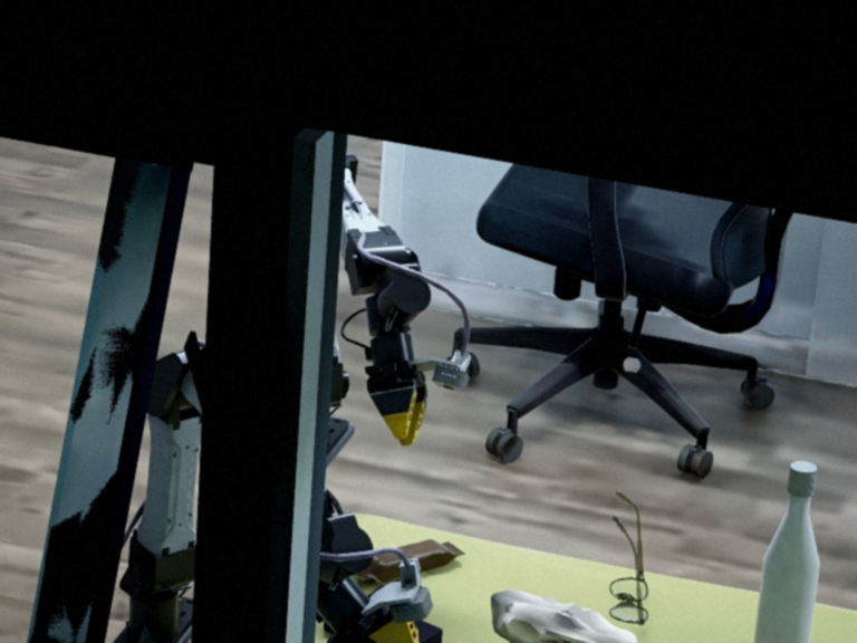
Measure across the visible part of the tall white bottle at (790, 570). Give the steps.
Actual span ≈ 7.1 cm
Edge pixels: (762, 567), (818, 574)
Apparent span = sqrt((818 - 762)^2 + (574 - 567)^2) = 56 px
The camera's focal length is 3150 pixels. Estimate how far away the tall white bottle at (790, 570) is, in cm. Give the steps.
Depth = focal length * actual span / apparent span = 3150 * 7.1 / 56 = 399.4 cm
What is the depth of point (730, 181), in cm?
298.0
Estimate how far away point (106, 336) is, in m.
3.127
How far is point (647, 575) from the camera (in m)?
4.382
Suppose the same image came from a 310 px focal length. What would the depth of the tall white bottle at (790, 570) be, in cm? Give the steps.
Depth = focal length * actual span / apparent span = 310 * 7.1 / 56 = 39.3 cm
